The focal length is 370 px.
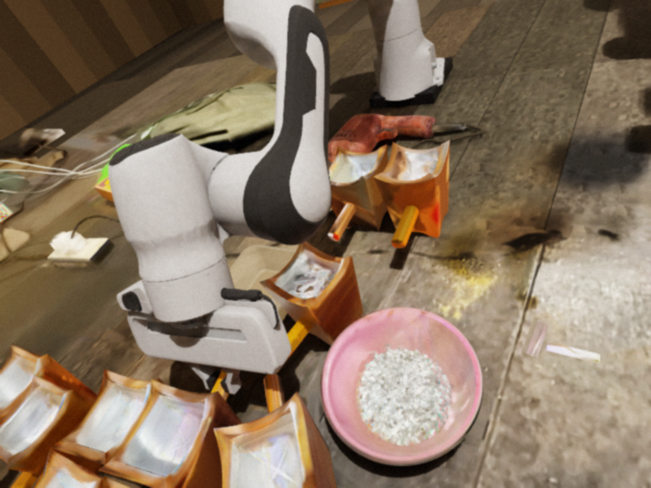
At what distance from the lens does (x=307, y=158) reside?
1.172 ft

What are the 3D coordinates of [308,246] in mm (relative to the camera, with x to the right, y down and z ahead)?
(-24, 3, 502)

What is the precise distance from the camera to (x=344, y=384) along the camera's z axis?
0.45 meters

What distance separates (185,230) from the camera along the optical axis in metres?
0.35

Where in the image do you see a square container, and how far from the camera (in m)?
[423, 187], 0.522 m

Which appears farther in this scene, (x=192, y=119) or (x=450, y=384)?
(x=192, y=119)

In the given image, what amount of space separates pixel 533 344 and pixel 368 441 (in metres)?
0.22

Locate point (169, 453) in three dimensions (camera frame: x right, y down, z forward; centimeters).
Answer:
(-16.2, 21.8, 38.0)

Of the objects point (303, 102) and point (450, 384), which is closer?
point (303, 102)

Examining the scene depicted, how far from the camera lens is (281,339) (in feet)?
1.27

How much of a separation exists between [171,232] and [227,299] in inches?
3.57

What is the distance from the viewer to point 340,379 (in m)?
0.45

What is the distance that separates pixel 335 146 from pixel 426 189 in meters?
0.31

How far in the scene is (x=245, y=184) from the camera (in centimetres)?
35.5

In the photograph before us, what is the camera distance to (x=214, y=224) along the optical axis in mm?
388

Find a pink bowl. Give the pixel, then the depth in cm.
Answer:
(339, 410), 41.8 cm

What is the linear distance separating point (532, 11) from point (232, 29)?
1.12 metres

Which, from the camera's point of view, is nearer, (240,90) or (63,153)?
(240,90)

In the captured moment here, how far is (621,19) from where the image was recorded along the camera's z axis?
91.5 centimetres
